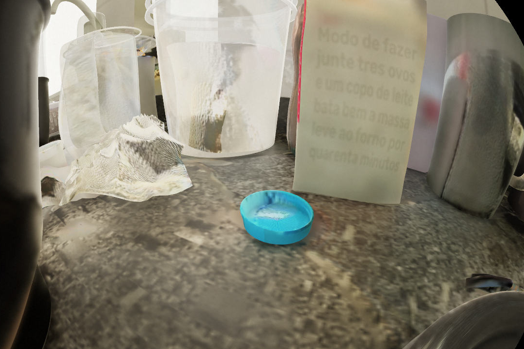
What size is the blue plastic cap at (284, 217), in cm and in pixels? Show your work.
Real size ≈ 5.5 cm
Opposite edges: (242, 217), (313, 217)
Size in the image = 313 − 242 = 71 px
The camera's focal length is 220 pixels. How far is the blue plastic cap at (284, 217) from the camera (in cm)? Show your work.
Depth = focal length × real size ÷ size in the image = 220 × 5.5 ÷ 71 = 17.0 cm
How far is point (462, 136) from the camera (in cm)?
15.8
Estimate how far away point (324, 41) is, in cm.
14.3
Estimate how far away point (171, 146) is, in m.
0.166
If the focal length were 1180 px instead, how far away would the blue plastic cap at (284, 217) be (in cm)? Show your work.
Depth = focal length × real size ÷ size in the image = 1180 × 5.5 ÷ 71 = 91.4 cm
